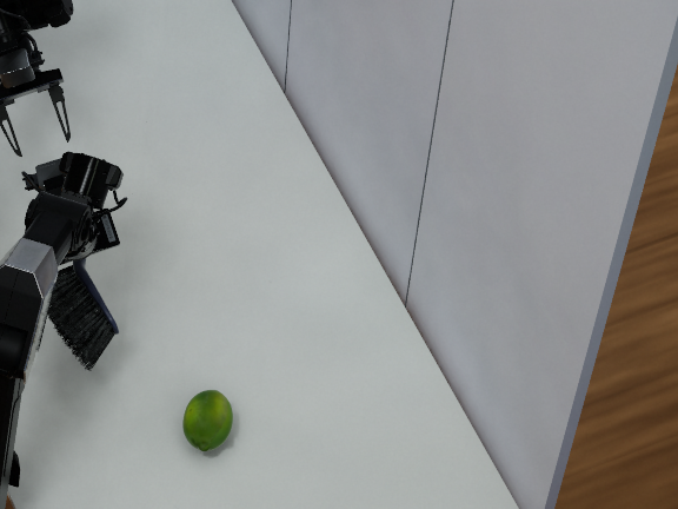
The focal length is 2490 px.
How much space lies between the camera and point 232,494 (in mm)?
3207

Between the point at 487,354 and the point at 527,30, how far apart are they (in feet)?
1.894

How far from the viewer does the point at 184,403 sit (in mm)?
3281

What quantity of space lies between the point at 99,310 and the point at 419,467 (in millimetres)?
463

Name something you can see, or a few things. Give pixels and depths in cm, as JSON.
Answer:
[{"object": "brush", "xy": [82, 322], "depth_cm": 319.0}, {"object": "green lime", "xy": [215, 414], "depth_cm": 320.3}]

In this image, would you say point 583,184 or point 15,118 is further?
point 15,118

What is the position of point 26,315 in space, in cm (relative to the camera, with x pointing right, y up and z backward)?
(-36.4, -7.1, -289.7)

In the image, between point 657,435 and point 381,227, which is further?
point 657,435

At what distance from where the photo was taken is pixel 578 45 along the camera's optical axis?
2.612 metres

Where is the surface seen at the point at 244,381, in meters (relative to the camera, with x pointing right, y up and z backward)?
(-0.126, -0.168, -3.307)

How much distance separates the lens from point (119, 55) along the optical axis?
3613 millimetres

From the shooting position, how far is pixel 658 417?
4133 millimetres

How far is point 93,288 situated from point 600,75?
35.20 inches

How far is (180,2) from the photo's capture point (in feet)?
12.067

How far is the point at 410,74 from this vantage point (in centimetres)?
311.2

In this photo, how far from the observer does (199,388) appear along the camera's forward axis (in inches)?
129.77

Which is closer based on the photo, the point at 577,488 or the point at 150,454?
the point at 150,454

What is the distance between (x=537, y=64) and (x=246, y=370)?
0.770 meters
